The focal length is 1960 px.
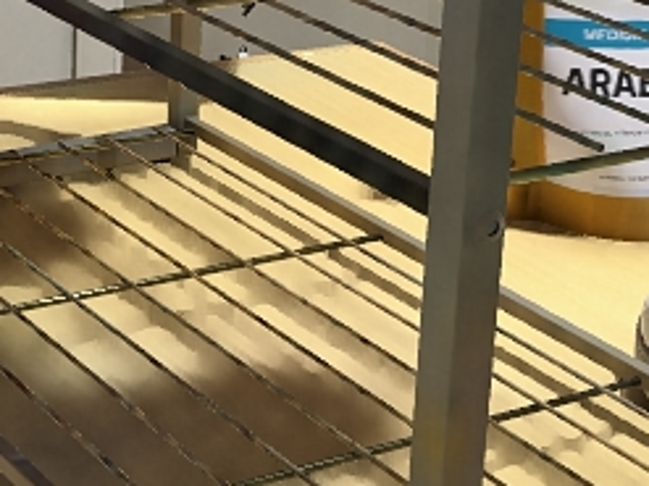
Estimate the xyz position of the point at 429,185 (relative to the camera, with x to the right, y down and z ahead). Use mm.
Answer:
(27, -15, 513)

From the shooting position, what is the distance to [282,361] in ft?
3.078

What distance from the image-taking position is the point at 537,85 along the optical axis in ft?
3.574

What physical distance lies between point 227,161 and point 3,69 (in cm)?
98.4

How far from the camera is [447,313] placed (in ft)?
1.658

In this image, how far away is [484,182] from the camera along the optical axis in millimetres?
493

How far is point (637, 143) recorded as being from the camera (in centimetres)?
109.1

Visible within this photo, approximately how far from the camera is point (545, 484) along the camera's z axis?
0.841 m

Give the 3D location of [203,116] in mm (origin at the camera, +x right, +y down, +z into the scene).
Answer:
(-79, -82, 1279)

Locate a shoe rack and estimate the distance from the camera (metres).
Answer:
[442, 455], 0.519 metres

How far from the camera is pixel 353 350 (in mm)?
954

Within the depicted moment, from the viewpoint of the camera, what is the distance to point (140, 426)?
0.865 metres
